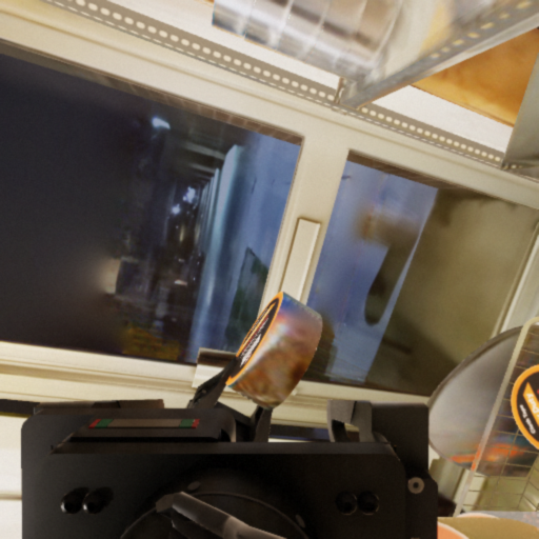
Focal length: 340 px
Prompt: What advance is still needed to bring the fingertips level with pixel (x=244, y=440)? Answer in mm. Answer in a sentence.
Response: In the gripper's forward direction, the gap from the tips to pixel (x=244, y=440) measures 201 millimeters.

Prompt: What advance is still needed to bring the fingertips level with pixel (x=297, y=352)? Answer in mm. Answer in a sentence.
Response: In the gripper's forward direction, the gap from the tips to pixel (x=297, y=352) measures 138 millimeters.

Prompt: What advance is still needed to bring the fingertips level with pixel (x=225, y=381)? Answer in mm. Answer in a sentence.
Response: In the gripper's forward direction, the gap from the tips to pixel (x=225, y=381) measures 188 millimeters.

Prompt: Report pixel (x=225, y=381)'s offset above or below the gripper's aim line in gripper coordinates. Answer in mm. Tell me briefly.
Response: The gripper should go 49 millimeters down.

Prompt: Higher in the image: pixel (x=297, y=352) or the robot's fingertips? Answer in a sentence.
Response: Pixel (x=297, y=352) is higher in the image.

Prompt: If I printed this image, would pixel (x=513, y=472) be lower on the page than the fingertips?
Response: Yes.

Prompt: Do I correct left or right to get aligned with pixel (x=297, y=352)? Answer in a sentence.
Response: With the gripper as reference, pixel (x=297, y=352) sits to the right.

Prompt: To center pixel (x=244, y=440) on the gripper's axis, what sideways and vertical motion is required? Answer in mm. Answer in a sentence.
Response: The gripper is lined up with pixel (x=244, y=440) once it moves 16 millimeters to the left and 123 millimeters down.

